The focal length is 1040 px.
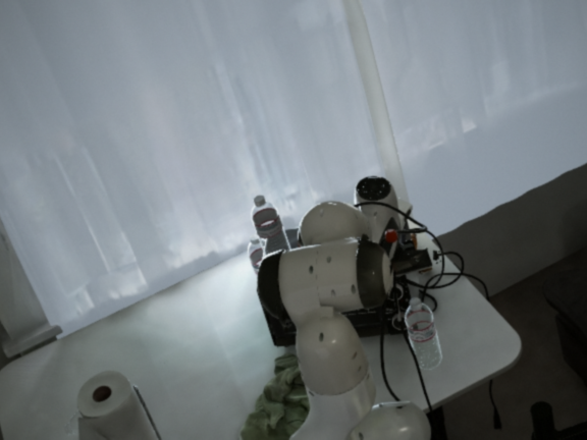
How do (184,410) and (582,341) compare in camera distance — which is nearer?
(184,410)

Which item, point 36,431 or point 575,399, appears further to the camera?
point 575,399

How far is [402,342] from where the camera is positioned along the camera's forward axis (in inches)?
98.44

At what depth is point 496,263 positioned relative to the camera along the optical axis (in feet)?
11.534

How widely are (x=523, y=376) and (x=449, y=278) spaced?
0.815 metres

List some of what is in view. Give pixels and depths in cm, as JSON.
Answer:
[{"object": "water bottle", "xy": [266, 218], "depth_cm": 240.9}]

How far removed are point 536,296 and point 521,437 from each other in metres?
0.594

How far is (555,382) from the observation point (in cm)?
323.4

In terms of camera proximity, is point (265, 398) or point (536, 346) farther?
point (536, 346)

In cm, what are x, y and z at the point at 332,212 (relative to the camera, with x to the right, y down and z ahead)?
(6.4, -1.2, 169.3)

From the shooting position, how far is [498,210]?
3.391 metres

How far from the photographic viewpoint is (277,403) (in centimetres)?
240.0

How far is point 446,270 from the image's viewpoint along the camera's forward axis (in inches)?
104.44

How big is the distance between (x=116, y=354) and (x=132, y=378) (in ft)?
0.361

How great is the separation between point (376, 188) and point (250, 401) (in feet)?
2.379

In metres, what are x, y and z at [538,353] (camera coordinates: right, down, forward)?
(0.791, 0.433, 3.339)

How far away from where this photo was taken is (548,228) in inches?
139.12

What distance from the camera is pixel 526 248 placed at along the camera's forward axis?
11.604ft
